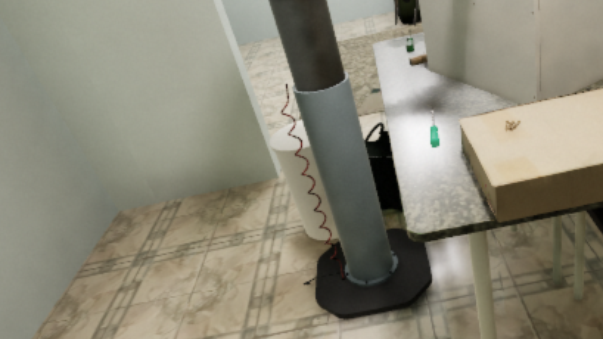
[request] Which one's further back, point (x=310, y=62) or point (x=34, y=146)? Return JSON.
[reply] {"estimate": "point (x=34, y=146)"}
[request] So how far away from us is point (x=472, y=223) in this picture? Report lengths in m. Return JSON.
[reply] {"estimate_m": 0.78}
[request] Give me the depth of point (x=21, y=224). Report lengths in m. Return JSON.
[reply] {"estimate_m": 2.29}
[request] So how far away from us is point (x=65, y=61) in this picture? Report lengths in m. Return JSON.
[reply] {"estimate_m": 2.56}
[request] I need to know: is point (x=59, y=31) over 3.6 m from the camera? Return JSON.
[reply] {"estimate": false}
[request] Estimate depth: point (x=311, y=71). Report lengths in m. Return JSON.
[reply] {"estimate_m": 1.41}
